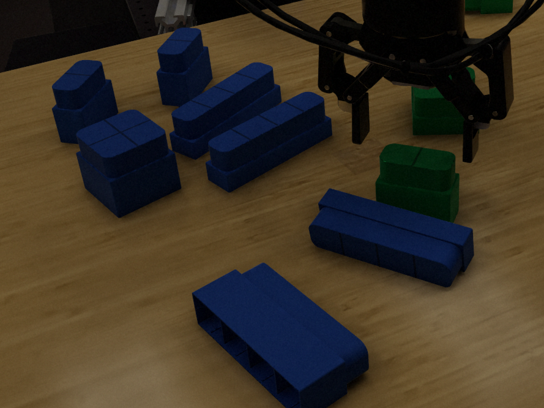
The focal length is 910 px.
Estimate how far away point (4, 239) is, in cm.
76.0
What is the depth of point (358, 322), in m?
0.663
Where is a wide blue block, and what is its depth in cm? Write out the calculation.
Position in the image: (258, 313)
Endpoints: (245, 368), (310, 299)
Apparent size = √((310 − 245)² + (368 − 299)²) = 95 px
True size ≈ 6.5 cm
Depth = focal length × true size / apparent size = 910 × 6.5 / 95 = 62.3 cm
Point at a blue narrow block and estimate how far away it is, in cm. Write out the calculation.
Position in the image: (365, 241)
Endpoints: (315, 217), (470, 261)
Apparent size = √((470 − 315)² + (261 − 217)²) = 161 px
True size ≈ 12.6 cm
Depth = focal length × true size / apparent size = 910 × 12.6 / 161 = 71.2 cm
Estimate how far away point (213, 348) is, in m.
0.647
